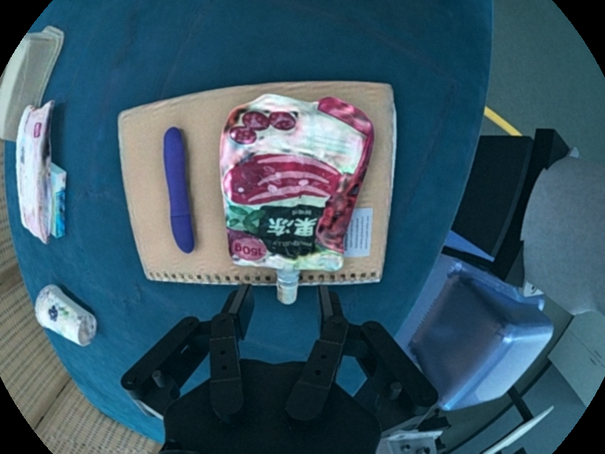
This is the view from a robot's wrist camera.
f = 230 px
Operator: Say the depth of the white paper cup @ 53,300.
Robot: 18.5 cm
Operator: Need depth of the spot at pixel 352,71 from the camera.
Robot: 14.3 cm
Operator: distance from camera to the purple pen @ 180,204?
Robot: 14.7 cm
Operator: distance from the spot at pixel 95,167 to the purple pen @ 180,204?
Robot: 13.7 cm
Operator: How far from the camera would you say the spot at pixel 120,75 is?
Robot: 13.8 cm
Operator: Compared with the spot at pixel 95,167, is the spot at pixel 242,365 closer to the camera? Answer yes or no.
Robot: yes
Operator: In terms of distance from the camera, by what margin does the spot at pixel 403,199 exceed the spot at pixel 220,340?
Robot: 7.9 cm
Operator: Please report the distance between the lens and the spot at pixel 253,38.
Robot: 13.5 cm
